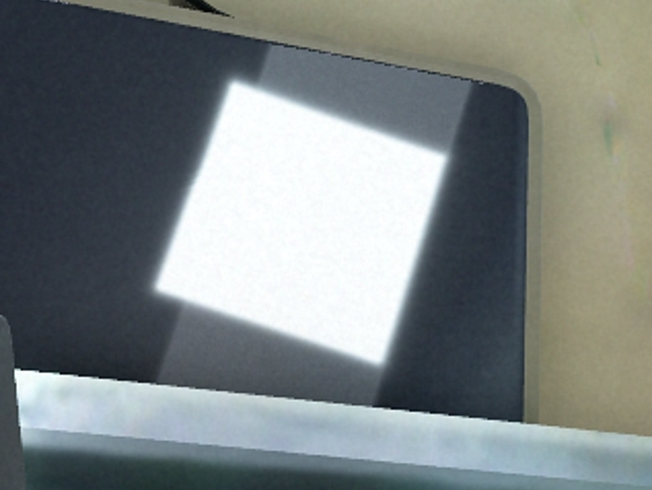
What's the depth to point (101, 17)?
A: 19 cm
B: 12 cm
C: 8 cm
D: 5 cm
A: 19 cm

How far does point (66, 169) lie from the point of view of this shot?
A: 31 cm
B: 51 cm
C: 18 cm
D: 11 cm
C: 18 cm

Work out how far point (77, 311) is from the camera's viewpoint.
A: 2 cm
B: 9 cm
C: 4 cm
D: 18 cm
D: 18 cm

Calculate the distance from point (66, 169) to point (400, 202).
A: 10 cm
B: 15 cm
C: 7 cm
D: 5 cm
D: 5 cm

